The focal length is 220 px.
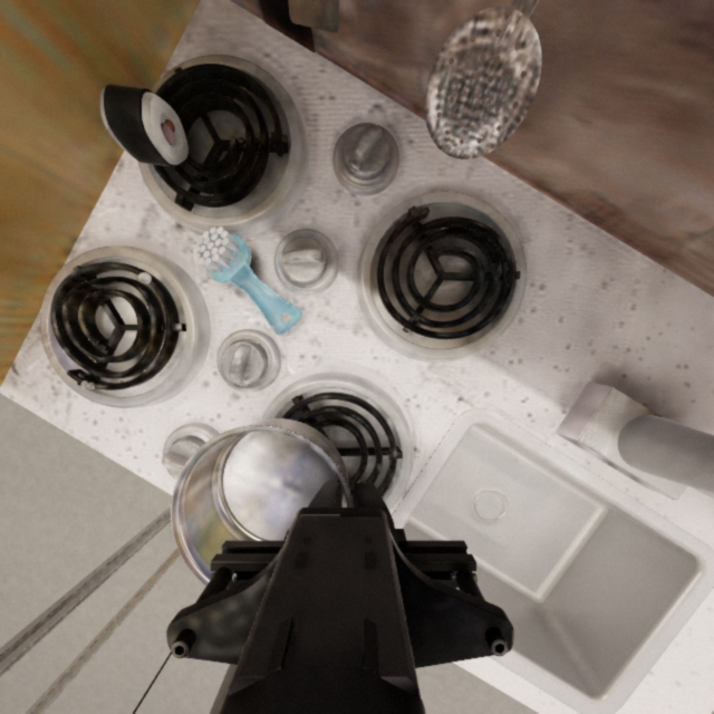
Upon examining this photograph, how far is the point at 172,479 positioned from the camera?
19.1 centimetres

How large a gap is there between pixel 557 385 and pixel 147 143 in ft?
1.121

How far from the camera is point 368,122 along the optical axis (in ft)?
0.575

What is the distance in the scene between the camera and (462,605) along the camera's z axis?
0.064 meters

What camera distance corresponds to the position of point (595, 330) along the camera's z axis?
179mm

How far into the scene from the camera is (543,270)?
0.178 metres

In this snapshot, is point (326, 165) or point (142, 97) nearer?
point (142, 97)

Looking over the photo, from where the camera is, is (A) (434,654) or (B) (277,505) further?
(B) (277,505)

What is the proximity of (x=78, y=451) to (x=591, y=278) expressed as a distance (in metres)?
1.492

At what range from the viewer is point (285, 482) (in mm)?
140

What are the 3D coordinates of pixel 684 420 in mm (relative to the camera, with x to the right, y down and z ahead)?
(273, 53, 181)

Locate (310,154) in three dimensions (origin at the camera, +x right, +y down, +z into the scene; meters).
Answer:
(-0.038, -0.166, 0.177)

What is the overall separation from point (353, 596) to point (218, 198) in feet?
0.751

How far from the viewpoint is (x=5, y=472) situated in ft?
2.773

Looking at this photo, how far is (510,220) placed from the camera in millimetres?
176

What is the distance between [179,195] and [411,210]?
6.91 inches

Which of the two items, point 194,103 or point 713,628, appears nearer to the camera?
point 194,103
